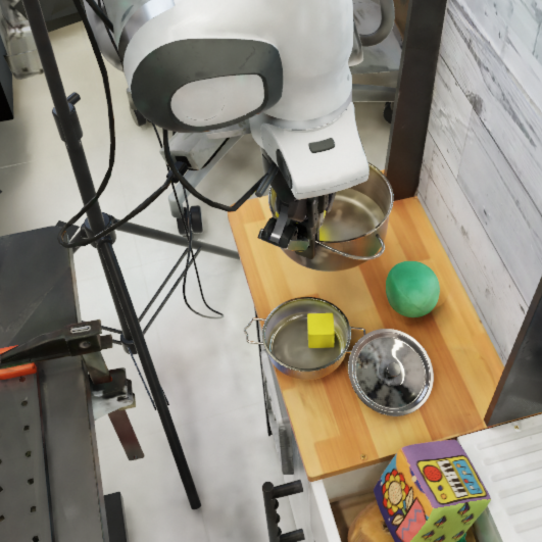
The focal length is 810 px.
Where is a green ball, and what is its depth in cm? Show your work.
Location: (416, 290)
Opposite edges: (412, 261), (412, 317)
Apparent span = 317 - 261 = 56 px
Physical span: about 6.4 cm
Depth = focal length * physical span / apparent span = 810 * 6.4 / 56 = 92.6 cm
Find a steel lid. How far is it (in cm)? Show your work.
Location: (385, 376)
Opposite edges: (390, 328), (390, 416)
Apparent span = 416 - 328 = 88 px
Physical span: about 9.8 cm
Depth = focal length * physical span / apparent span = 810 * 9.8 / 88 = 90.2 cm
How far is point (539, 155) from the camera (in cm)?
73.0
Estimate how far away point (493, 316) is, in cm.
91.4
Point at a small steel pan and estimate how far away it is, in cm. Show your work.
Location: (293, 341)
Opposite edges: (275, 308), (338, 365)
Apparent span = sqrt((338 - 275)^2 + (365 - 308)^2) = 85 px
Physical span: about 9.8 cm
Depth = focal length * physical span / apparent span = 810 * 9.8 / 85 = 93.4 cm
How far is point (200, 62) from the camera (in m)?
0.560
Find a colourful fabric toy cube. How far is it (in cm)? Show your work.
Location: (434, 507)
Opposite edges: (382, 517), (476, 470)
Apparent span = sqrt((476 - 382)^2 + (517 - 470)^2) = 105 px
Physical span: about 10.7 cm
Depth = focal length * physical span / apparent span = 810 * 10.7 / 105 = 82.5 cm
